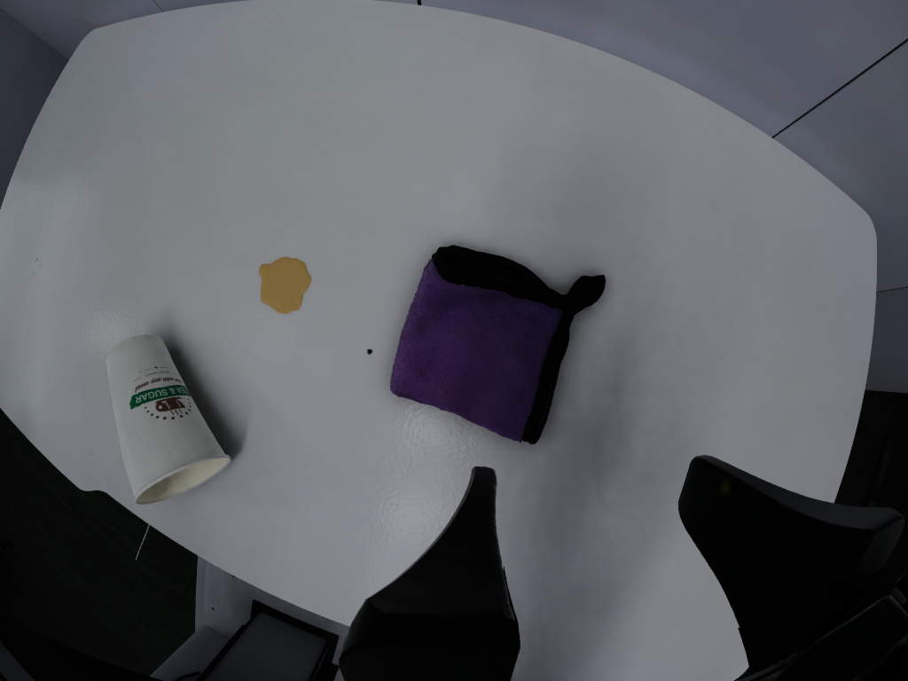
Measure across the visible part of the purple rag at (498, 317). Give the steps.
Real size ≈ 11.3 cm
Opposite edges: (461, 416), (519, 264)
Size in pixels = √((519 - 461)² + (416 - 264)²) = 163 px
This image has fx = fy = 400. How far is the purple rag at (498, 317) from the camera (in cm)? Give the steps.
Depth = focal length × real size / size in pixels = 400 × 11.3 / 163 = 27.7 cm
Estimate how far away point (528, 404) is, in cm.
26.3
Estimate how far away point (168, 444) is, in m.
0.215
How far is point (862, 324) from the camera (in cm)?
27.6
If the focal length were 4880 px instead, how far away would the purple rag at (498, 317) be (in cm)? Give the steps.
Depth = focal length × real size / size in pixels = 4880 × 11.3 / 163 = 338.3 cm
